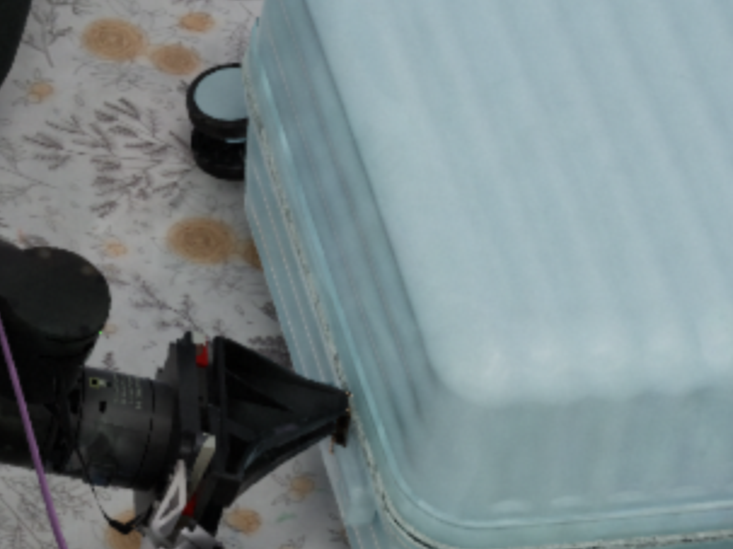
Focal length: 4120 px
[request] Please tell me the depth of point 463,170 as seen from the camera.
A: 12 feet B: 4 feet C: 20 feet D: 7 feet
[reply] D
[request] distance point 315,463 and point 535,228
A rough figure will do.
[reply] 1 foot.
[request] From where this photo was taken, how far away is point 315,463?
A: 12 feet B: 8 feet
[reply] B
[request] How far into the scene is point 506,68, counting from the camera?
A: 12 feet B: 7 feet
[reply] B
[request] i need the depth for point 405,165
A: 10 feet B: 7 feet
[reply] B
